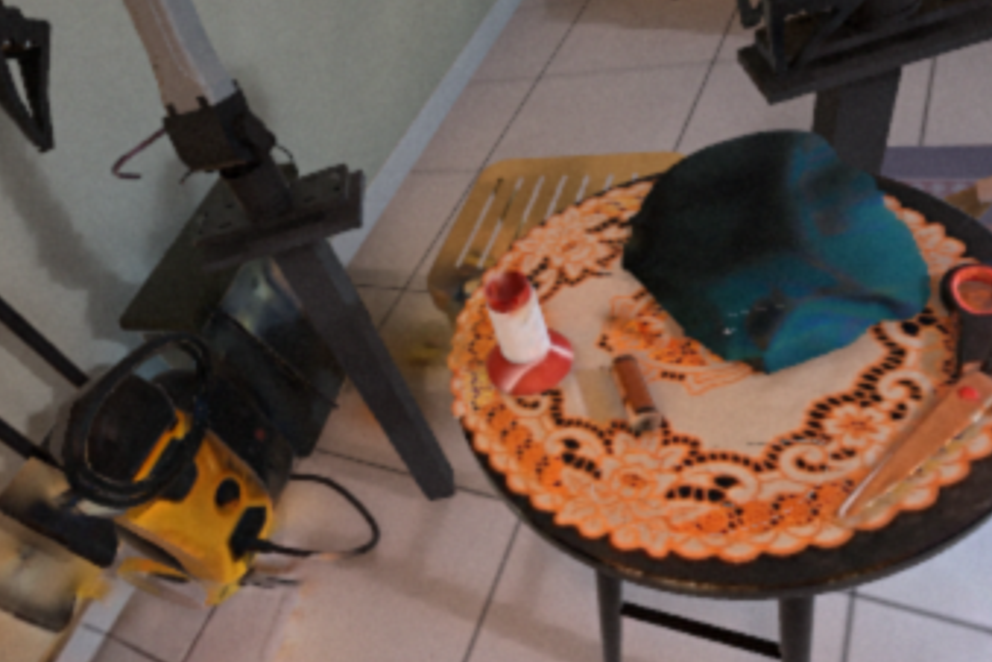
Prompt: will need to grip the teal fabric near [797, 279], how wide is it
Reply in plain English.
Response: Close to 20.0 centimetres.

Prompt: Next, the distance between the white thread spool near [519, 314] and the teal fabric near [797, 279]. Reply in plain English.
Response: ~22.2 centimetres

